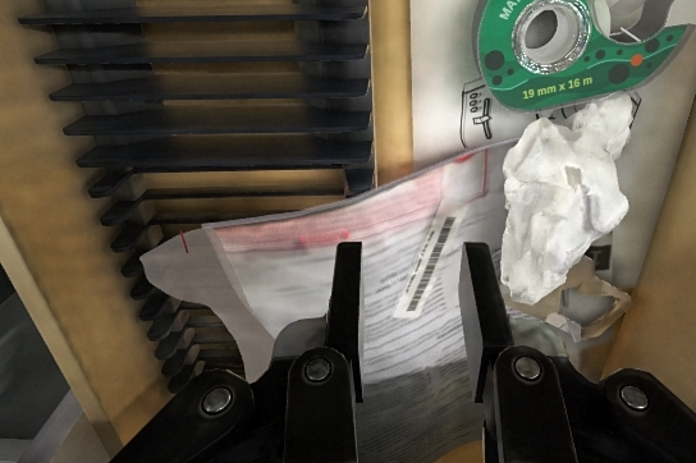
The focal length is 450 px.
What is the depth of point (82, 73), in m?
0.22
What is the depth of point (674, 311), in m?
0.26
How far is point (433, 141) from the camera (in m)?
0.25
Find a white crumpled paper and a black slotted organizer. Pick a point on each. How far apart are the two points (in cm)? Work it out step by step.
White crumpled paper: at (550, 238), depth ≈ 22.4 cm
Black slotted organizer: at (228, 137), depth ≈ 24.5 cm
Difference in the image plane ≈ 17.8 cm
Depth difference = 24.5 − 22.4 = 2.1 cm
Total distance = √(difference in the image plane² + depth difference²) = √(17.8² + 2.1²) = 17.9 cm
